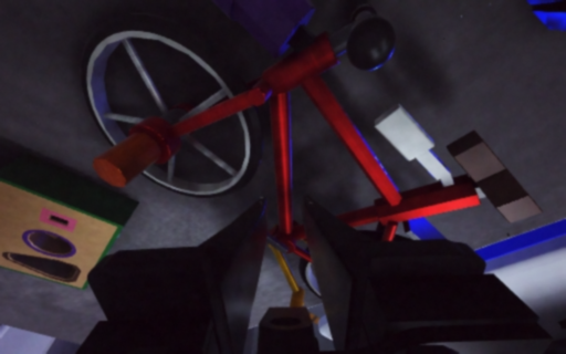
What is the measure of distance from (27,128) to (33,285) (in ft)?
0.735

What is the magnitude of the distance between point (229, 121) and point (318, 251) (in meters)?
0.091

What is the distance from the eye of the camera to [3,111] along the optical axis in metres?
0.136

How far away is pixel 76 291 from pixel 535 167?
446 mm

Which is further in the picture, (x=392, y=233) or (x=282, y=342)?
(x=392, y=233)

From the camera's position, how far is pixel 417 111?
0.453 ft

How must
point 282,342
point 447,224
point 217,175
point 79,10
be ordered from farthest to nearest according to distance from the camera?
point 447,224 > point 217,175 > point 79,10 > point 282,342

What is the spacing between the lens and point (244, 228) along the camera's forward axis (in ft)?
0.304

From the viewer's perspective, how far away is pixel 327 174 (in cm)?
16.6

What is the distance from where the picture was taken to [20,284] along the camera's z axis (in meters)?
0.258

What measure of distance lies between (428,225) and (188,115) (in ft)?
0.471

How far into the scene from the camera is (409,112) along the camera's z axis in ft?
0.454

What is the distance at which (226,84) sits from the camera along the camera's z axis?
0.100 m

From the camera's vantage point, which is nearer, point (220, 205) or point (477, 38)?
point (477, 38)

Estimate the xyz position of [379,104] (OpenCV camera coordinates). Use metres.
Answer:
(0.056, -0.042, 0.135)

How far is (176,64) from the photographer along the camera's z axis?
0.398 ft

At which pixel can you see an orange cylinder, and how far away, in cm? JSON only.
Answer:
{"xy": [111, 166], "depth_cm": 9.1}

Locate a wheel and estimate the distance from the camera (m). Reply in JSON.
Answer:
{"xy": [119, 33], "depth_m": 0.098}

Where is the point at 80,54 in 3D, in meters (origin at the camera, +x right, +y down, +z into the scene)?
(-0.102, -0.061, 0.118)

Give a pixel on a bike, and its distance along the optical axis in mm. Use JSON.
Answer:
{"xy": [368, 54], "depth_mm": 50}
